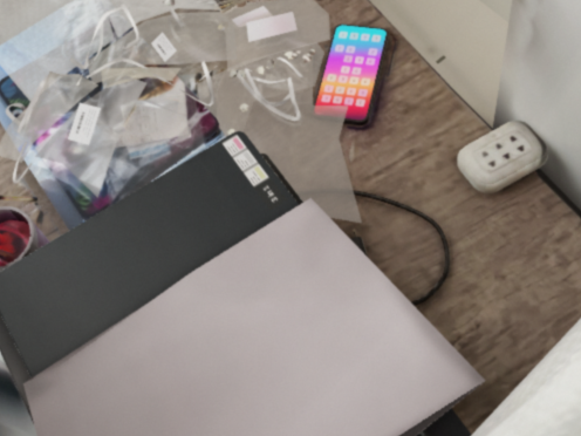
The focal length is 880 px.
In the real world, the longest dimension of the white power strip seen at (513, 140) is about 0.10 m.
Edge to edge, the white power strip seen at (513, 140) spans 0.07 m.
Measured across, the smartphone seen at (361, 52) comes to 0.07 m.
